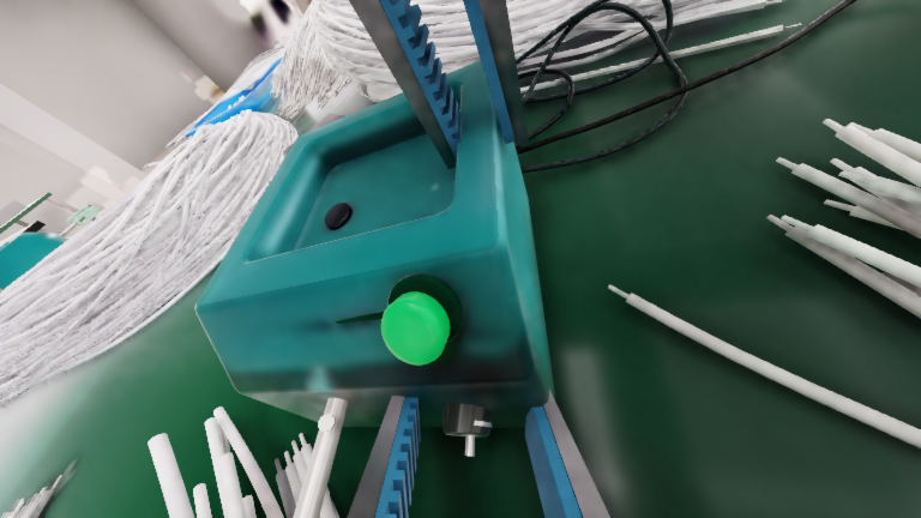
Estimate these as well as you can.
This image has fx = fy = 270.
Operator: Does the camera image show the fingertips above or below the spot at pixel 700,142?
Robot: Below.
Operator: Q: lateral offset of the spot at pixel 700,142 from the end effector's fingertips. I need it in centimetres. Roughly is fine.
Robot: 11 cm to the right.
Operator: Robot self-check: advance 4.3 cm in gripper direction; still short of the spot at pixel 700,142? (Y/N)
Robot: Y.
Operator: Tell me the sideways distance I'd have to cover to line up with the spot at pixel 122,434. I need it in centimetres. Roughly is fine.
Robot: 22 cm to the left.
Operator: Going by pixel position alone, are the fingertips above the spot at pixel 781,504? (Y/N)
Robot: Y.
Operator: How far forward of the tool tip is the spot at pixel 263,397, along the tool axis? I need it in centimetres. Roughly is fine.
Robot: Around 1 cm.
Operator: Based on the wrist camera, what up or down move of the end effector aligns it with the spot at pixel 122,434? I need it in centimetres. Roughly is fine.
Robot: 9 cm down.
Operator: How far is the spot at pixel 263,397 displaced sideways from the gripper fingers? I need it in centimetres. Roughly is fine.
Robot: 7 cm to the left.
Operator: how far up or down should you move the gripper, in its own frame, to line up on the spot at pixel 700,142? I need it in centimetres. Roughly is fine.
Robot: 8 cm up.
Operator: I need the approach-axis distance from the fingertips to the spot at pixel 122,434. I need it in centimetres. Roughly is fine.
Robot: Around 7 cm.
